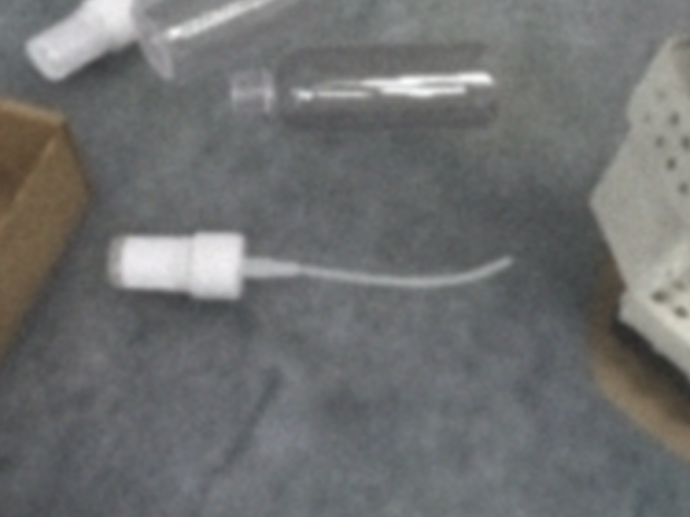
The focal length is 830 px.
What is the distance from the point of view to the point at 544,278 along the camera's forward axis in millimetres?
323

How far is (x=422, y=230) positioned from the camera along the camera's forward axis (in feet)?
1.087

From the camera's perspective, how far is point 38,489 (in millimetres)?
278

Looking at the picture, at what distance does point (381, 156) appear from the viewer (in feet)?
1.144

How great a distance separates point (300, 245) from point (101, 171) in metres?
0.085

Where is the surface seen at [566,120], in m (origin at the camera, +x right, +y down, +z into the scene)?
(0.101, -0.063, 0.364)

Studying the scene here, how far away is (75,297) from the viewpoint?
1.022 feet

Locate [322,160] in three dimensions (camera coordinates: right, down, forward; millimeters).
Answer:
(-8, -41, 346)

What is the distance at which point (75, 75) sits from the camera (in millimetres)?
362

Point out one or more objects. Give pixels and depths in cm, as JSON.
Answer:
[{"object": "clear bottle", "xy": [263, 5], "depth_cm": 34.5}]

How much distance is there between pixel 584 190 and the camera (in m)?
0.345

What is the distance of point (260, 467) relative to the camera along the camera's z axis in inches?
11.15

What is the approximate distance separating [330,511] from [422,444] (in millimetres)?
38
